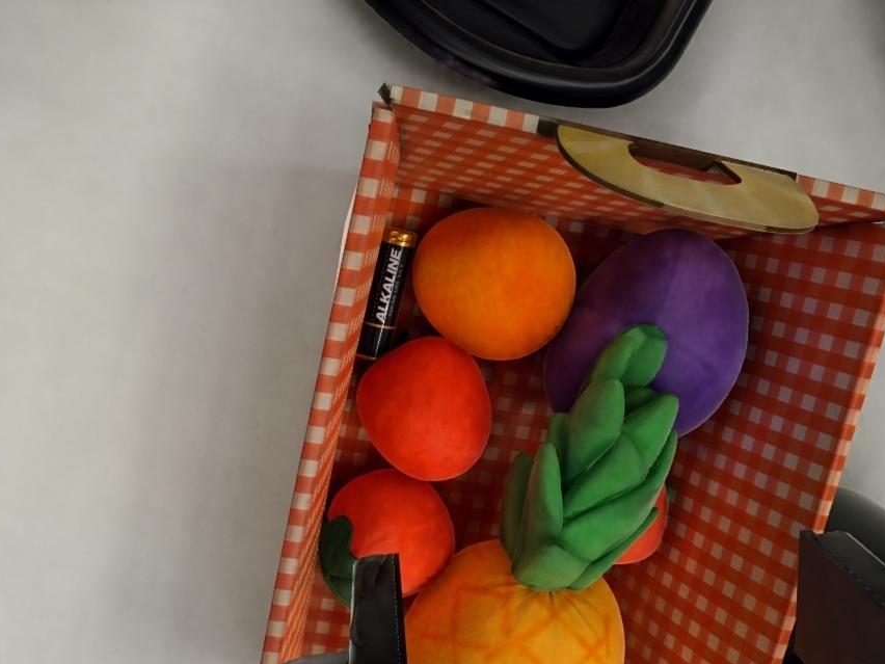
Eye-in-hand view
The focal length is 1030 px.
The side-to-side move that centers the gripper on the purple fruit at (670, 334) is seven centimetres right.
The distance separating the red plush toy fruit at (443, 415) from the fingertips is nineteen centimetres.
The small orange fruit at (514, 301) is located nineteen centimetres from the end effector's fingertips.
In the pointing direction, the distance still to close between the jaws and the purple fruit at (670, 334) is eighteen centimetres.
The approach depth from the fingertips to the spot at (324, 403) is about thirteen centimetres.
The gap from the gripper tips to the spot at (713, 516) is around twenty-three centimetres.
